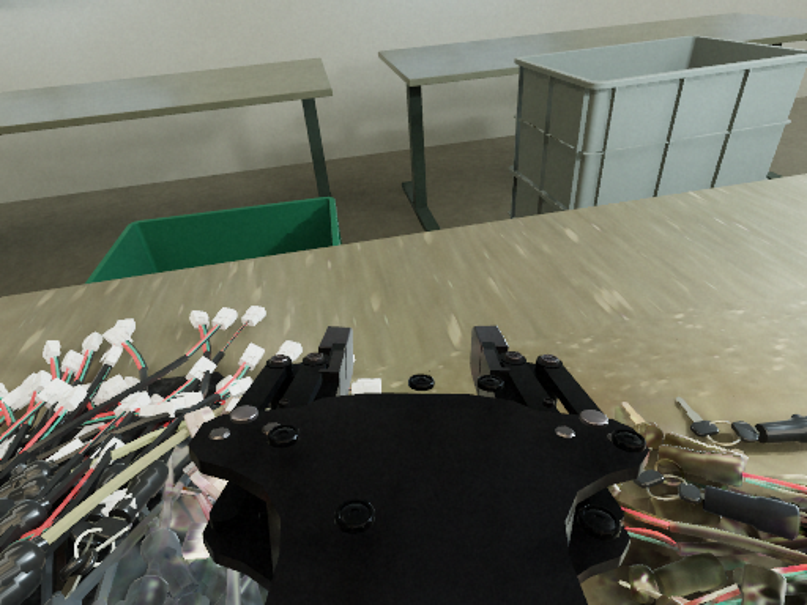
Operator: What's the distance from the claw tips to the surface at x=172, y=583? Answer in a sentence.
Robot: The distance separating the surface at x=172, y=583 from the fingertips is 0.252m.
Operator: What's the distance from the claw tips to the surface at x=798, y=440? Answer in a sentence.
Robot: The distance separating the surface at x=798, y=440 from the fingertips is 0.421m.
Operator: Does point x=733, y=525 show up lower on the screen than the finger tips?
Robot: Yes.
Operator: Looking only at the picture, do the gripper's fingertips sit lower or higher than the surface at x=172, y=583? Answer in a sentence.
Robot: The gripper's fingertips are higher in the picture.
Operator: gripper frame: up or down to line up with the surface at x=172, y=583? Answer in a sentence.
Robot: In gripper coordinates, the vertical direction toward the surface at x=172, y=583 is down.
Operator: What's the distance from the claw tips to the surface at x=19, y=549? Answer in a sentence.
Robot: The distance separating the surface at x=19, y=549 from the fingertips is 0.287m.
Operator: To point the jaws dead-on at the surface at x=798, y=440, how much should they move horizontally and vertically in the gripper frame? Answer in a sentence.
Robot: The alignment correction needed for the surface at x=798, y=440 in the gripper frame is 0.330m right and 0.175m down.
